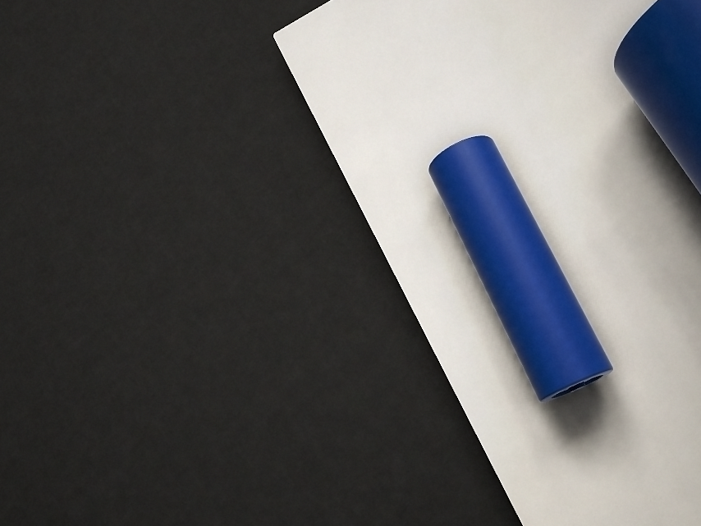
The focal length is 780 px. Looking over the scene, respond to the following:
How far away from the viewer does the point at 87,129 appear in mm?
195

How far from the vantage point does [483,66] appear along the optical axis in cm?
16.4

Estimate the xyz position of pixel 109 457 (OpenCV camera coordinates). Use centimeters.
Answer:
(-5.3, 4.3, 17.2)

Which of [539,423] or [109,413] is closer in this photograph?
[539,423]

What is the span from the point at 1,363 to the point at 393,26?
121mm

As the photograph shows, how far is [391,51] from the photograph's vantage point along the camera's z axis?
0.171 m

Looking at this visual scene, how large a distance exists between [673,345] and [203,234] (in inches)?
4.03

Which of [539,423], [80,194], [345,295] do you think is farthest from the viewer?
[80,194]

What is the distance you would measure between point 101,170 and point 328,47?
64 mm

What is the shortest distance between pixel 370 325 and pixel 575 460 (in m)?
0.048

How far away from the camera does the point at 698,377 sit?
0.139 meters

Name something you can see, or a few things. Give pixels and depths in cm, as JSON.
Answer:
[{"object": "thin blue rod", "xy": [530, 324], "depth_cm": 13.5}]

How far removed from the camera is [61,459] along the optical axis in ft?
0.573

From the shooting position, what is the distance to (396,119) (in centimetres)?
16.6

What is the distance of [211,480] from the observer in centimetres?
16.4

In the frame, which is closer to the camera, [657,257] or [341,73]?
[657,257]

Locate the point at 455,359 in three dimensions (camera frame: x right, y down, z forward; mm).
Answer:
(20, 19, 151)

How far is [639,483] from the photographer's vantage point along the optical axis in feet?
0.450
